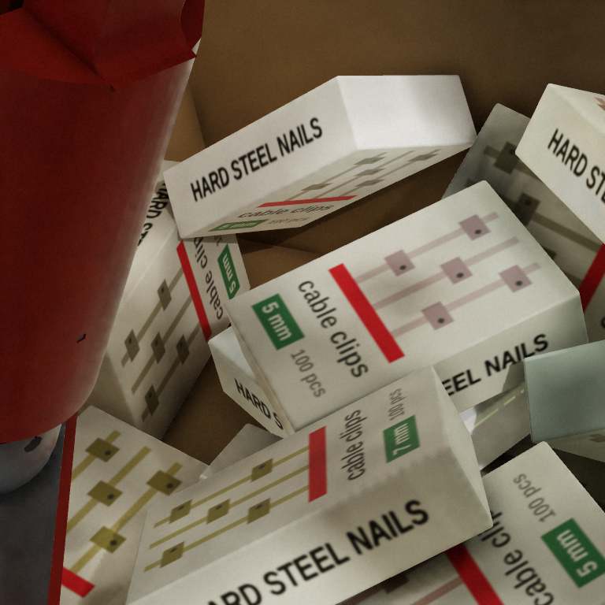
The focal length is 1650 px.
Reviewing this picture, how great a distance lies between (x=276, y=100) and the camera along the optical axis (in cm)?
61.2

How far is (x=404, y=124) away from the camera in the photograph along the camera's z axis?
1.763ft

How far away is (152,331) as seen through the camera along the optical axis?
57.7 cm

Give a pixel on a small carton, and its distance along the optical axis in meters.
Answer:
(315,172), 0.534 meters

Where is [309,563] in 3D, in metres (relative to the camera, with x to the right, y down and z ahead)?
(0.002, 0.065, 0.409)

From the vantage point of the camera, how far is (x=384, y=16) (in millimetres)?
569

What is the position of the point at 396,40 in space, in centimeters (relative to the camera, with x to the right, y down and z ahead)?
(3.3, -9.1, 57.2)

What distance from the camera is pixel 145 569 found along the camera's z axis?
0.429m

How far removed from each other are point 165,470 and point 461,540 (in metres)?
0.135

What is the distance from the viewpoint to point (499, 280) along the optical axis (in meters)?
0.488

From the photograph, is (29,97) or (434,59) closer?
(29,97)

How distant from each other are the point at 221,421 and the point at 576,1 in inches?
7.63

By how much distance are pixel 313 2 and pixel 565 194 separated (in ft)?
0.452

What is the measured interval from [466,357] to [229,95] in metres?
0.189

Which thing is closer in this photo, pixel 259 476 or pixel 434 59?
pixel 259 476

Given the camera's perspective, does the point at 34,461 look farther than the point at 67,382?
Yes

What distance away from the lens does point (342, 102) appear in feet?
1.711

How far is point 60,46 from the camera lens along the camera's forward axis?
0.221 meters
